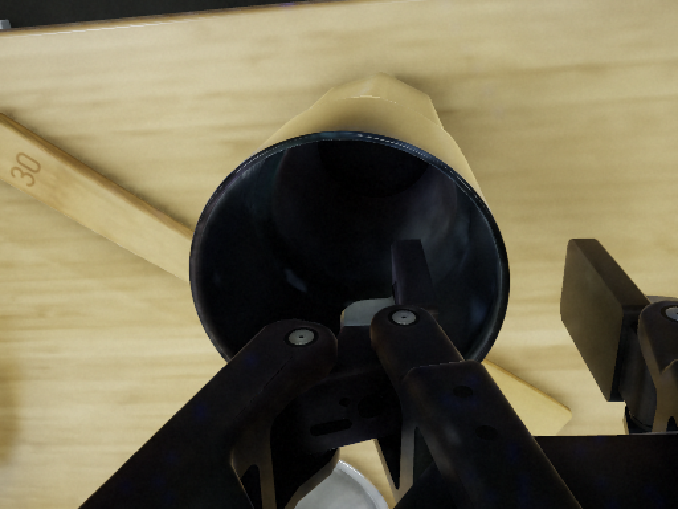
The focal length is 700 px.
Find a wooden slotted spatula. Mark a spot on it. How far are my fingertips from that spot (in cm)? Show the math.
Where the fingertips would meet: pixel (490, 271), depth ≈ 17.2 cm
Wooden slotted spatula: pixel (164, 232), depth ≈ 30.2 cm
Ahead = object depth - fingertip depth = 30.2 - 17.2 = 13.0 cm
Right of the fingertips ≈ -11.2 cm
Down from the fingertips ≈ -1.3 cm
Straight-line distance = √(ahead² + right² + down²) = √(13.0² + (-11.2)² + (-1.3)²) = 17.2 cm
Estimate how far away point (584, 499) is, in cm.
8.7
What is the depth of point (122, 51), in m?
0.28
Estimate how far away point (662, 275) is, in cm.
29.9
